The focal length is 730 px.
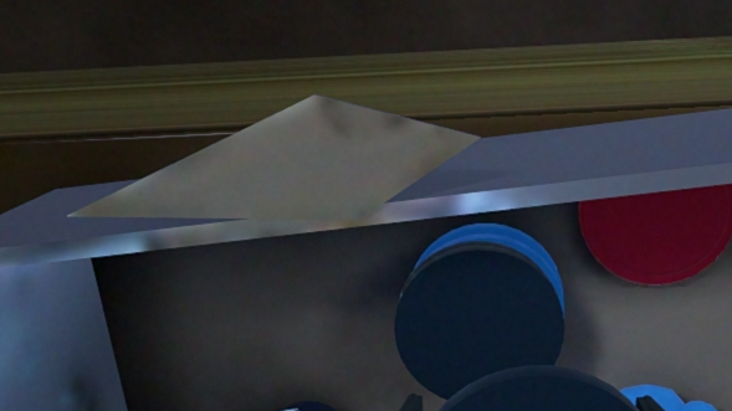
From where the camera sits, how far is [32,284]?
0.676 feet

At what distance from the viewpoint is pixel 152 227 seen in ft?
0.545

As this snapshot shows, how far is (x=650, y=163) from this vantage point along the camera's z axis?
0.152 meters

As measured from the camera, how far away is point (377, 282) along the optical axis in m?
0.224

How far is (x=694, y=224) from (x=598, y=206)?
0.091 feet

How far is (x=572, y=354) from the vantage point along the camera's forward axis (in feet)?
0.726

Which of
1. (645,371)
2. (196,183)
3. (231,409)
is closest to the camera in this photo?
(196,183)

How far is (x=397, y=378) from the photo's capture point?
0.760ft

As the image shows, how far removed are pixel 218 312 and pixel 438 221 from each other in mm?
74

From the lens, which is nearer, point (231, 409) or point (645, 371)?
point (645, 371)

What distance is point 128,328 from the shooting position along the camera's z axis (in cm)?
23.9

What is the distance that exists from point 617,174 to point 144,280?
5.88 inches

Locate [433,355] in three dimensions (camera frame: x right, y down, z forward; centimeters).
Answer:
(1.8, 4.1, 19.7)

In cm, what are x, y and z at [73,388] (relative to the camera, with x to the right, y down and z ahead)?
(-8.1, 5.2, 22.0)

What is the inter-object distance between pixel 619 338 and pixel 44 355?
0.163 metres

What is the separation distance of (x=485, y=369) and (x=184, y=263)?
9.7cm

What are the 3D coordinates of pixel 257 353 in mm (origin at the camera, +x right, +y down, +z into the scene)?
(-33, 46, 236)

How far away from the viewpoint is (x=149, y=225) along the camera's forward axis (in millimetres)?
169

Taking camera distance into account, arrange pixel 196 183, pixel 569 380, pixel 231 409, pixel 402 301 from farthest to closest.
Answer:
pixel 231 409 > pixel 402 301 > pixel 196 183 > pixel 569 380

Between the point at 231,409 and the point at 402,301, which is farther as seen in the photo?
the point at 231,409

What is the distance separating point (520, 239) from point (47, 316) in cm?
13.0

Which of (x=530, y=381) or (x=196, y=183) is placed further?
(x=196, y=183)

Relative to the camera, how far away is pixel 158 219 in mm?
173
